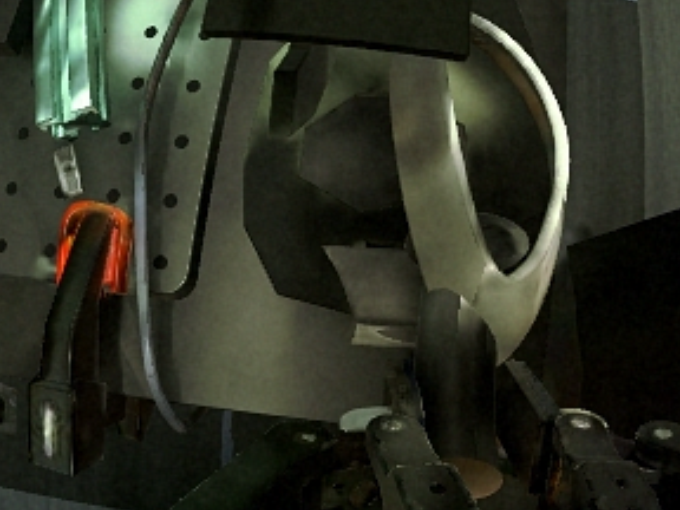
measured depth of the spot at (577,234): 112.1 cm
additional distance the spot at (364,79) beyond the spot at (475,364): 10.0 cm
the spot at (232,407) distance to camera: 24.0 cm
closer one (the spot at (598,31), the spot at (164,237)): the spot at (164,237)
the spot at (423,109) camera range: 17.0 cm
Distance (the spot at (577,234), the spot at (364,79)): 98.0 cm
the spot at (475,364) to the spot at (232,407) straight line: 12.3 cm
